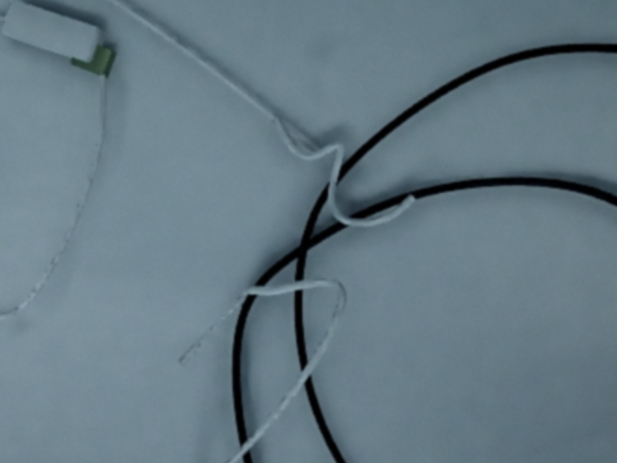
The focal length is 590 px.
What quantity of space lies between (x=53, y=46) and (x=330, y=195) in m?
0.12

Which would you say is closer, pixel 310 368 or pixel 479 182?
pixel 310 368

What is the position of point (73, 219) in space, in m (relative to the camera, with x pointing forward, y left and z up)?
(0.223, 0.087, 0.004)

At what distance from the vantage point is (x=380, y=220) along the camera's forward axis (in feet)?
0.65

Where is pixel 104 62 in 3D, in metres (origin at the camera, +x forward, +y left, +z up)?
(0.220, 0.074, 0.061)

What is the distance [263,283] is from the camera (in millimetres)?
207

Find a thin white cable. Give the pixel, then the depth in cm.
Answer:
(210, 331), 21.6 cm

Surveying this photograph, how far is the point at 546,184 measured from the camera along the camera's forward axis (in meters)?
0.20

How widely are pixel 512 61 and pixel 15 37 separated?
17.9 centimetres

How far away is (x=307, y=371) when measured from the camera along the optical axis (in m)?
0.15

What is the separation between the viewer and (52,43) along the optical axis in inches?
8.67

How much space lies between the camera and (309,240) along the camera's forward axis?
0.21 m

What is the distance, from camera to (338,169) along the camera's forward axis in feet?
0.66

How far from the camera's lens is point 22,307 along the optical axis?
0.738 feet

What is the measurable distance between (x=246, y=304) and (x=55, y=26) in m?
0.12
